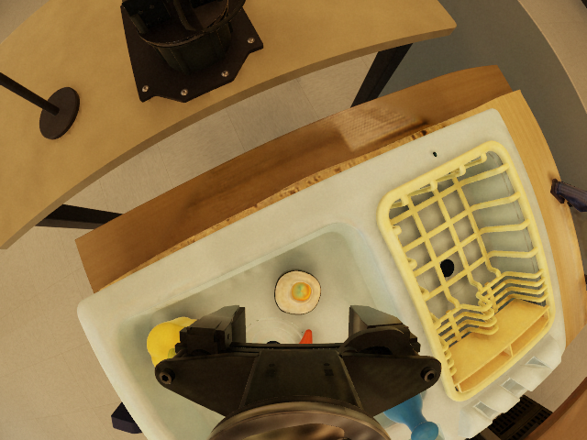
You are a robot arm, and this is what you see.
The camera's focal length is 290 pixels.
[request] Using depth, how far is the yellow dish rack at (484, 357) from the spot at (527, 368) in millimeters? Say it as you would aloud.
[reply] Fifty-five millimetres.
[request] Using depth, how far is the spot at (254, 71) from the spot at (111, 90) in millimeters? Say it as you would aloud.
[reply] One hundred eighty-six millimetres.
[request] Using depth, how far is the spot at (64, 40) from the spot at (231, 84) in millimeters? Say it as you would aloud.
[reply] Three hundred twenty-four millimetres.
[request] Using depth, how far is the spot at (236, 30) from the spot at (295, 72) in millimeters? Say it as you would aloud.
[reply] Ninety-three millimetres.
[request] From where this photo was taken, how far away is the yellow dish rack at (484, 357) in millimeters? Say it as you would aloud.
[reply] One hundred seventy-nine millimetres.
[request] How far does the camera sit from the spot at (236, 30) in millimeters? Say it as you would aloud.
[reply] Two hundred ninety millimetres.
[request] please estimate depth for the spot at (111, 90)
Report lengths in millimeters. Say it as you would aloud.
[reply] Two hundred eighty-eight millimetres.
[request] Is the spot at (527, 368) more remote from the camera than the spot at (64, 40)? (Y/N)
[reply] N.
